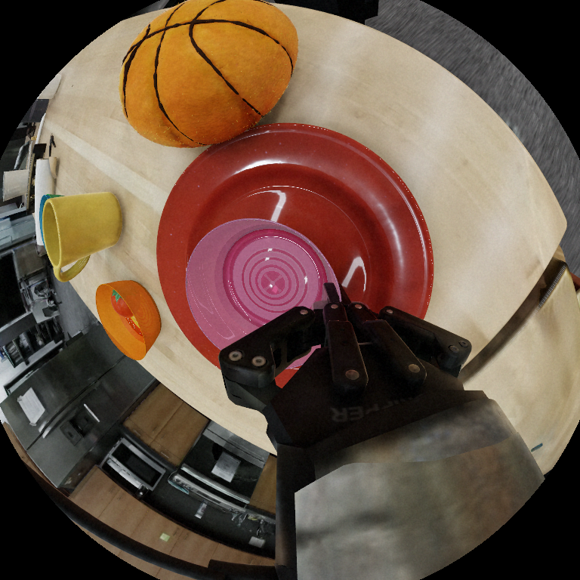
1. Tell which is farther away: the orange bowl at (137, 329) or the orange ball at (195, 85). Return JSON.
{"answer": "orange bowl"}
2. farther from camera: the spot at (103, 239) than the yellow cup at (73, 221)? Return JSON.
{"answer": true}
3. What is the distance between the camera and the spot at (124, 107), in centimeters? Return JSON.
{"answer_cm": 8.0}
